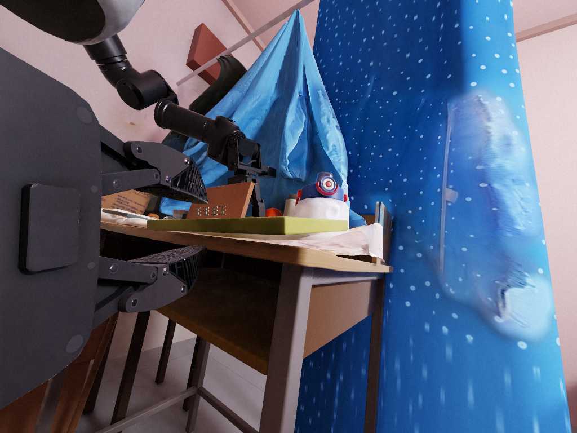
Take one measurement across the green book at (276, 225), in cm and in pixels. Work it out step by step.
Real size ≈ 22.8 cm
Opposite edges: (147, 225), (347, 225)
Apparent size = 347 - 147 = 200 px
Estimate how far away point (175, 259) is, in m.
0.132
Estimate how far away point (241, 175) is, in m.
0.586
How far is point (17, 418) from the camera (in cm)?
57.2
